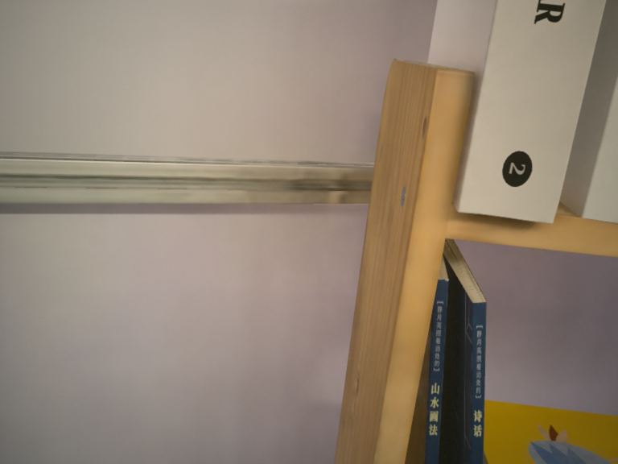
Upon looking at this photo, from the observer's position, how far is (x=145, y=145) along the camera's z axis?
428 millimetres

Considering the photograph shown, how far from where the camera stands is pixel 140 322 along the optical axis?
470 mm

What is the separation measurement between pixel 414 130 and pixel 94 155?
25.4cm

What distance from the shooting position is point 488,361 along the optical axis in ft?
2.033

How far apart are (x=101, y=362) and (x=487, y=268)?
1.204 feet

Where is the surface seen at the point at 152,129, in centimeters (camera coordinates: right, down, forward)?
(-11.4, -7.5, 42.6)

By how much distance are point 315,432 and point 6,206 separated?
13.58 inches

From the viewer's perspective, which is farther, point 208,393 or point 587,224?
point 208,393

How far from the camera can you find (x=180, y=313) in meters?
0.480

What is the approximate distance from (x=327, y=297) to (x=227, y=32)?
0.240 m

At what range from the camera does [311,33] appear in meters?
0.442

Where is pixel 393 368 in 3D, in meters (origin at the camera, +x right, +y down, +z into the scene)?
(0.036, 0.058, 0.247)

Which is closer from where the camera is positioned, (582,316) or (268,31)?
(268,31)

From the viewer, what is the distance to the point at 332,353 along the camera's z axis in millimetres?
547

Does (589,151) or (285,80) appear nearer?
(589,151)

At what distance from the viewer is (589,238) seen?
0.741 feet

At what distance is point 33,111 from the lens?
39.5cm
